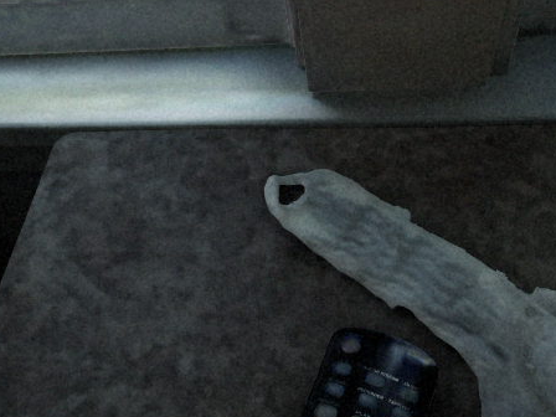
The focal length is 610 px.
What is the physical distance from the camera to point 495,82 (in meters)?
0.439

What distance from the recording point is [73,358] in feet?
0.986

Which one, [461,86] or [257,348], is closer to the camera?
[257,348]

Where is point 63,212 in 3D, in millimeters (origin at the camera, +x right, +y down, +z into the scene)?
(-123, 2, 354)

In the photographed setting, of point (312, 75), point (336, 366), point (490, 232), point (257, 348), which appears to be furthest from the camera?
point (312, 75)

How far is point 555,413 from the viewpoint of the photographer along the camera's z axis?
0.221 meters

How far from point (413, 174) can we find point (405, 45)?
11.4 cm

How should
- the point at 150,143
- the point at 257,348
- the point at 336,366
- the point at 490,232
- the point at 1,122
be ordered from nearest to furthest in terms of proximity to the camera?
the point at 336,366 < the point at 257,348 < the point at 490,232 < the point at 150,143 < the point at 1,122

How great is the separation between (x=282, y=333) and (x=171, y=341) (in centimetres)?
5.4

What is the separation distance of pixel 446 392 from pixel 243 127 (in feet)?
0.816

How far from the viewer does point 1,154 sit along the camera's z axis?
557 mm

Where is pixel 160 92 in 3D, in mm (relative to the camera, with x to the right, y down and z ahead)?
(-92, -91, 476)

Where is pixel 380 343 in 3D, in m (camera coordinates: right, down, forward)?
(0.044, 0.058, 0.265)

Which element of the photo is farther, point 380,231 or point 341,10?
point 341,10

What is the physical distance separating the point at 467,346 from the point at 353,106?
0.724ft

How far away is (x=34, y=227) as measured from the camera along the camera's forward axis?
35.0cm

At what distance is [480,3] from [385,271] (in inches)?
7.54

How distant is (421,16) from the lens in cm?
38.8

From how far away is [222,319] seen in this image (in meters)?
0.303

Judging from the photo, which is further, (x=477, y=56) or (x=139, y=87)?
(x=139, y=87)

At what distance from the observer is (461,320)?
279 millimetres

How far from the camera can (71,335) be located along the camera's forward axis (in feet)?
1.010

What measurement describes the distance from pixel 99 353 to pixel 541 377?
199 mm
